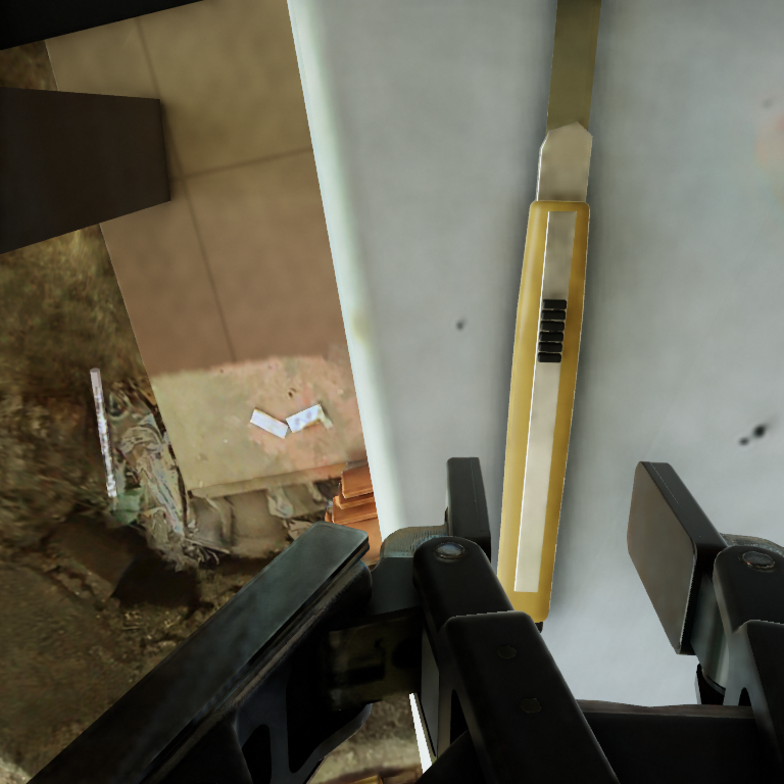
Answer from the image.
Follow the gripper's pointing line: does it get within 2 inches of the yellow utility knife located at (535, 347)? Write 1 for yes and 0 for no.
Answer: 1
Sideways adjustment for the spot at pixel (565, 180)?
Answer: 0.1 inches right
Is my end effector aligned on the spot at pixel (572, 283) inside 1.1 inches? Write 1 for yes and 0 for no.
Answer: 0
Which direction, up or down in its own view, must the hand go to point right at the spot at pixel (565, 180)?
Answer: up
Estimate the distance from the fingertips to the spot at pixel (521, 486).
Answer: 1.1 inches
